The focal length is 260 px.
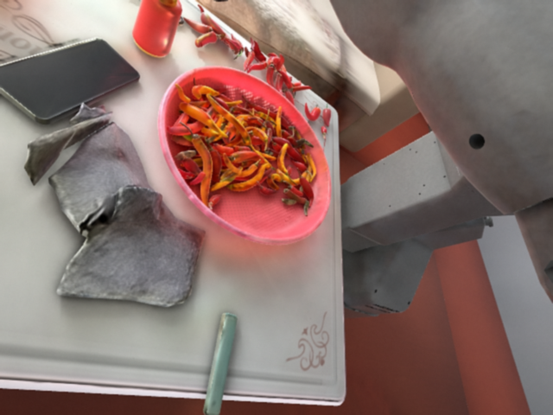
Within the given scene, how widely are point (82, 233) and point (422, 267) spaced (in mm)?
951

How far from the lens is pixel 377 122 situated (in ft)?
4.663

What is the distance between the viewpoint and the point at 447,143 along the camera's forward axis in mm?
201

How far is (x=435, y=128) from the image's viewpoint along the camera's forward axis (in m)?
0.207

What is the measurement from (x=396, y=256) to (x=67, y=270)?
81.3 cm

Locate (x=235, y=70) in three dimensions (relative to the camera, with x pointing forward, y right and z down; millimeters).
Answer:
(525, -81, -272)

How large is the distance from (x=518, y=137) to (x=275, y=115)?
0.487 m

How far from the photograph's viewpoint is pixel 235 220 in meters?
0.445

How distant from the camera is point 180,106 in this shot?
445 mm

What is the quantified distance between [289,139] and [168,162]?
0.291 m

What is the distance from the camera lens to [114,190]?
33.0 cm

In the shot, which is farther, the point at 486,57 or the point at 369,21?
the point at 369,21

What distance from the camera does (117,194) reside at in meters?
0.321

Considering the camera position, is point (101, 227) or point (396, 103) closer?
point (101, 227)

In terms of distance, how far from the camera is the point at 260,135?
522 mm

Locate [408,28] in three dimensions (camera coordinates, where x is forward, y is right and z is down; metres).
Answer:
(0.202, 0.101, -0.136)

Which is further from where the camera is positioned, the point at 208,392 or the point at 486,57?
the point at 208,392

